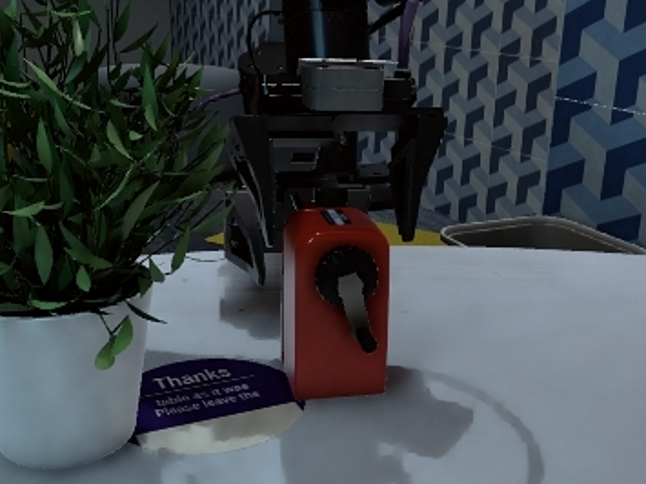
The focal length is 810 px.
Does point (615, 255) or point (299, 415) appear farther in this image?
point (615, 255)

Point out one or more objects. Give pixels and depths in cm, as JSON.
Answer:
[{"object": "green plant", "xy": [48, 270], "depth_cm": 37.8}, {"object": "red pencil sharpener", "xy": [324, 297], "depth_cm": 49.9}]

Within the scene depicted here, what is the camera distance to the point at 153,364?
1.896 ft

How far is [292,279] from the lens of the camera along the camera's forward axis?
0.518 m

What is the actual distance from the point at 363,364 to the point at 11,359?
215mm

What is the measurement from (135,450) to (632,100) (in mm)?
756

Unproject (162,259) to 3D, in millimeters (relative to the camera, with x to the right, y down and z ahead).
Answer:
(-156, 17, 799)

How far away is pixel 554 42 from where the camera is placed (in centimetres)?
165.1

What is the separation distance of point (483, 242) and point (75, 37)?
29.28 inches

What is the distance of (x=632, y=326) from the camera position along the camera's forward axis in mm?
657

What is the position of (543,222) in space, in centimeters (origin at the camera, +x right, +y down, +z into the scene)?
(30.5, -2.6, 109.8)

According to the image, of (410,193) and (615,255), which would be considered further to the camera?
(615,255)

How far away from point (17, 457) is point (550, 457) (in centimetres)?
30.3

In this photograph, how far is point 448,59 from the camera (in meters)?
1.977

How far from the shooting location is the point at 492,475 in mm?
449

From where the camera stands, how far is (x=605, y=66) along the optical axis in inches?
39.47

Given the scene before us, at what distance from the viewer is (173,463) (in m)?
0.459
